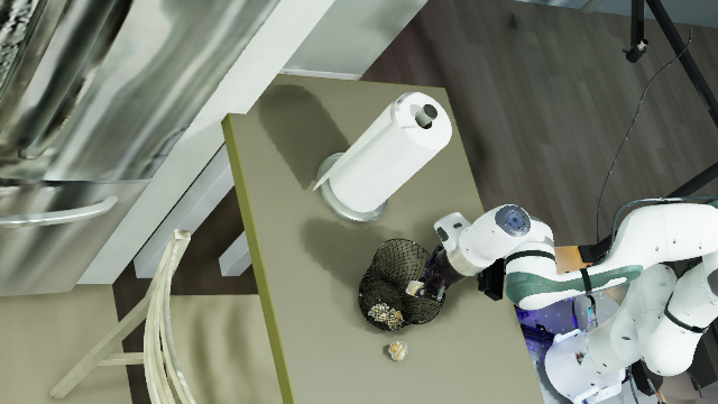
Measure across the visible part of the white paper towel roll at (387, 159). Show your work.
Physical size ≈ 13.9 cm
Edge pixels: (362, 134), (407, 179)
Apparent size = sqrt((407 - 362)^2 + (179 - 134)^2) = 64 px
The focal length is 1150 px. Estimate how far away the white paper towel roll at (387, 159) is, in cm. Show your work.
Depth = focal length * physical size / apparent size = 1150 * 13.9 / 64 = 249.8 cm
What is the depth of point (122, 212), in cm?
273.8
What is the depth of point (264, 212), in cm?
245.3
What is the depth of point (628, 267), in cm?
216.3
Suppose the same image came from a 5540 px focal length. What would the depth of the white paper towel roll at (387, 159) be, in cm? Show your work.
Depth = focal length * physical size / apparent size = 5540 * 13.9 / 64 = 1203.2 cm
